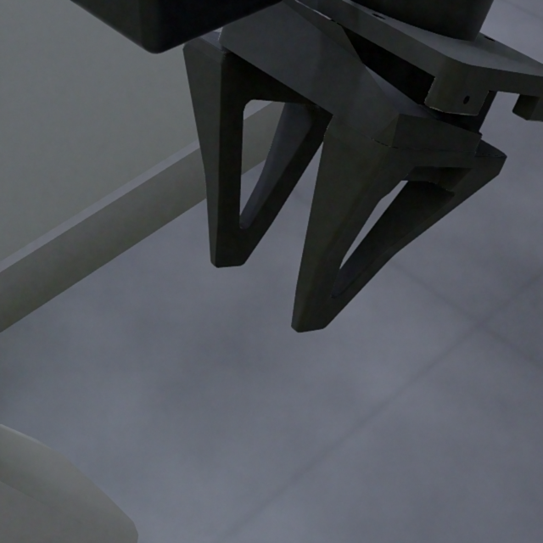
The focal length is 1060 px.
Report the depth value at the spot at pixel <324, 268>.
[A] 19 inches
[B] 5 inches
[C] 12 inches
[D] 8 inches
[C]
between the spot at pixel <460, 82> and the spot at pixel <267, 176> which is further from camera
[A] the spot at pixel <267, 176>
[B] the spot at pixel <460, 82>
[A]
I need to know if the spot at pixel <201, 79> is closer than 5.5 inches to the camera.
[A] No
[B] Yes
[A]
